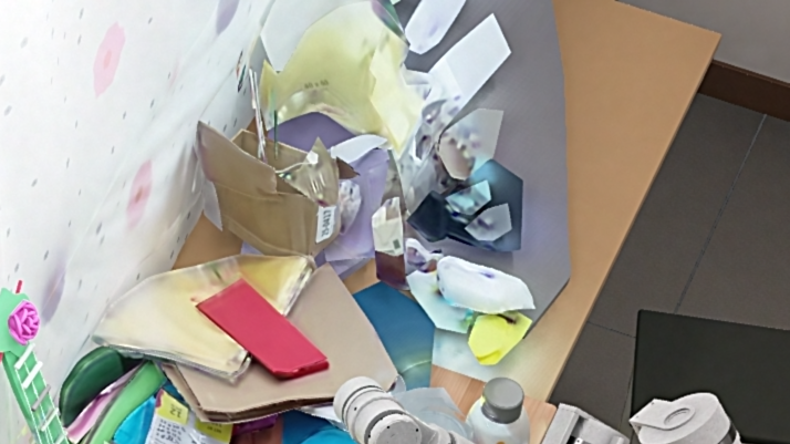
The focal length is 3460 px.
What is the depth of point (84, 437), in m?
4.597
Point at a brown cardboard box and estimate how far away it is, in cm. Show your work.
Position in the image: (264, 182)
Edge pixels: (212, 126), (330, 242)
Size in the image = √((330 − 212)² + (242 − 126)²) = 165 px
Physical size ≈ 23.5 cm
Distance = focal length × physical size ÷ size in the image = 3460 × 23.5 ÷ 165 = 492.8 cm
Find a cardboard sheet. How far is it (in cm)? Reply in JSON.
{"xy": [214, 416], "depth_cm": 458.5}
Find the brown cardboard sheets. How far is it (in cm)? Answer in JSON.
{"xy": [313, 308], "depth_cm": 479.3}
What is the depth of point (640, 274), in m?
6.080
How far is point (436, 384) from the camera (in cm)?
484.9
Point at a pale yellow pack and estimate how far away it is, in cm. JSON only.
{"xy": [168, 302], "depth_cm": 475.5}
